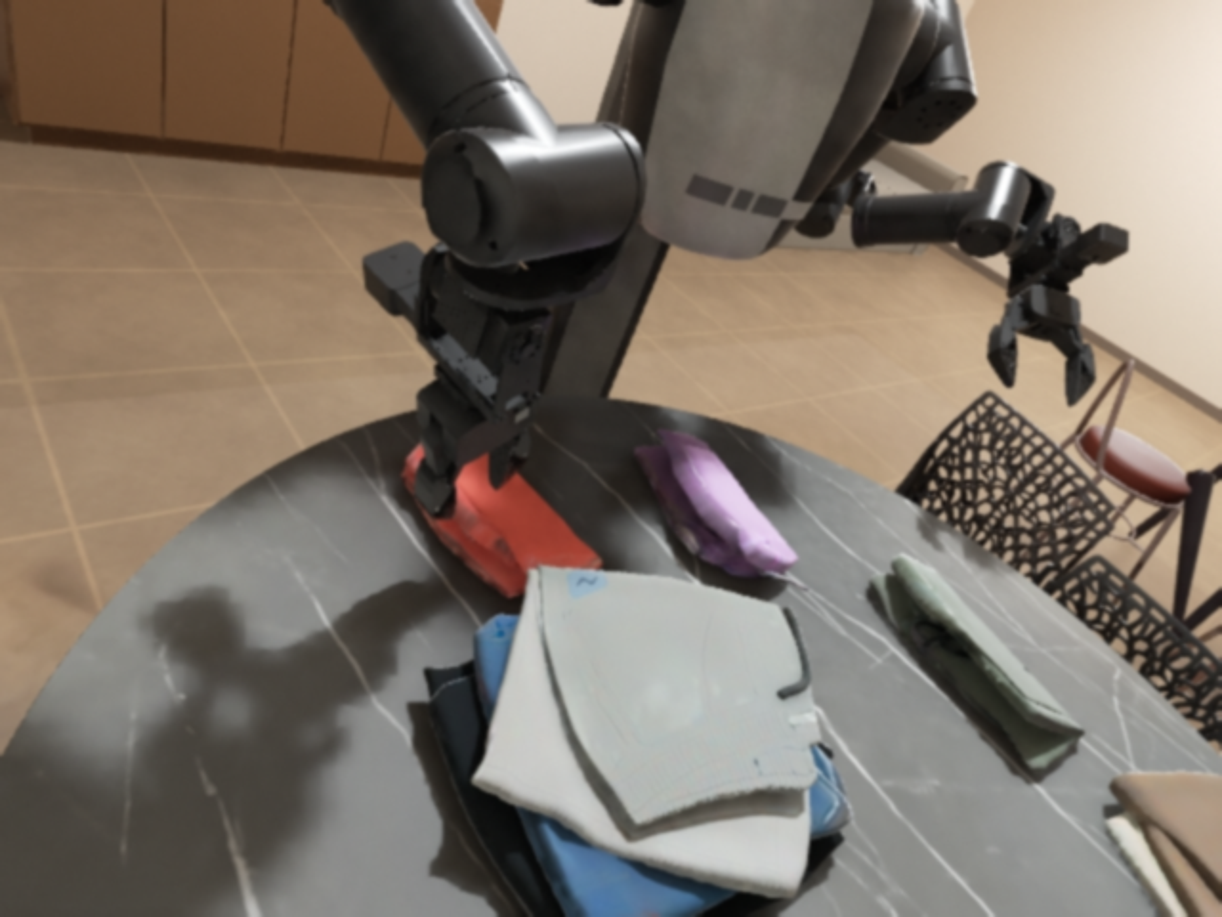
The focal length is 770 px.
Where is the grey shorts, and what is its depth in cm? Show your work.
Pixel: (661, 719)
Edge pixels: (502, 679), (813, 762)
Span in pixels = √((813 - 502)² + (762 - 679)²) = 322 px
Physical span ≈ 25.7 cm
Depth = focal length × physical span / span in pixels = 770 × 25.7 / 322 = 61.5 cm
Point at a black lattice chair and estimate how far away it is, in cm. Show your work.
Pixel: (923, 463)
Edge pixels: (937, 436), (1072, 549)
Span in pixels = √((1072 - 937)² + (549 - 436)²) = 176 px
Physical span ≈ 36.9 cm
Depth = focal length × physical span / span in pixels = 770 × 36.9 / 176 = 161.4 cm
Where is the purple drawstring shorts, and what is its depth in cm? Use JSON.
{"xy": [711, 509], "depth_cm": 87.8}
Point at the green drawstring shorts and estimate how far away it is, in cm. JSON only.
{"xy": [1005, 688], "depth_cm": 82.7}
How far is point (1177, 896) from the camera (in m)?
0.730
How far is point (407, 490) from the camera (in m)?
0.831
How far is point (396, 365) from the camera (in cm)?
236.8
